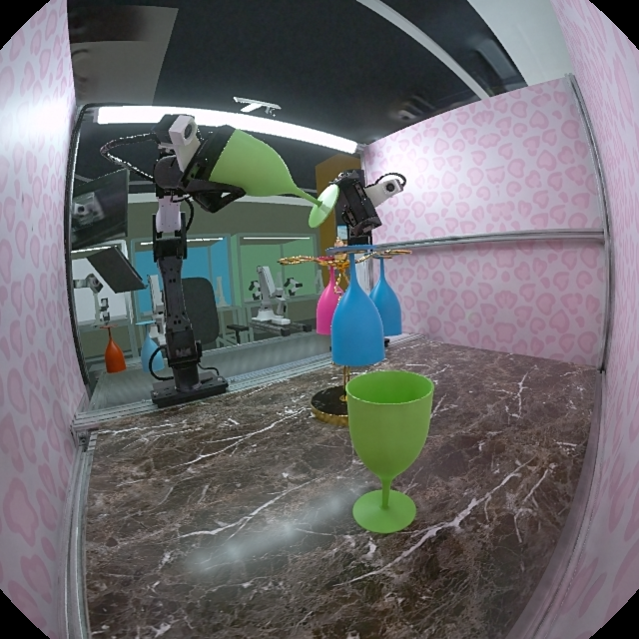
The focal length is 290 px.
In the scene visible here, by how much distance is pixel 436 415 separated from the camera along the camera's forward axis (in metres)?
0.49

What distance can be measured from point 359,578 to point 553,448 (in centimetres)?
35.0

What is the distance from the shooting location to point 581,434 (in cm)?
31.5

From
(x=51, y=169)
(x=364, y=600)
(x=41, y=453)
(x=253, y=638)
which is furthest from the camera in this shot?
(x=51, y=169)

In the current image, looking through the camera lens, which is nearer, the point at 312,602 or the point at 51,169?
the point at 312,602

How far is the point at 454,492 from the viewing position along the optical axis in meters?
0.29

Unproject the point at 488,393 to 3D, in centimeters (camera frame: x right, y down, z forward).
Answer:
(37.4, 16.5, 54.7)

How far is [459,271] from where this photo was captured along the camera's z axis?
3.264 ft

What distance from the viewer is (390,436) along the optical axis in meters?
0.22

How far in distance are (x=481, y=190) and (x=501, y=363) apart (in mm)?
613

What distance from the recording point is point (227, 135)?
337mm

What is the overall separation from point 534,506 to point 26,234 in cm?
91.7

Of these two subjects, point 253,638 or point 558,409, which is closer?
point 253,638

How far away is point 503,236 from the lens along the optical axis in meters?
0.80

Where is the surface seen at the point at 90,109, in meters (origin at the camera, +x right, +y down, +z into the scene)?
(-0.769, -0.705, 0.558)

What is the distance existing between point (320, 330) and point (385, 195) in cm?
33.8

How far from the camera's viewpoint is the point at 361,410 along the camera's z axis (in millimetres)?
232

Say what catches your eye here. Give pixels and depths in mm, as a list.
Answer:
- orange-red wine glass (112,355): 839 mm
- pale blue wine glass (146,348): 852 mm
- green wine glass (261,177): 326 mm
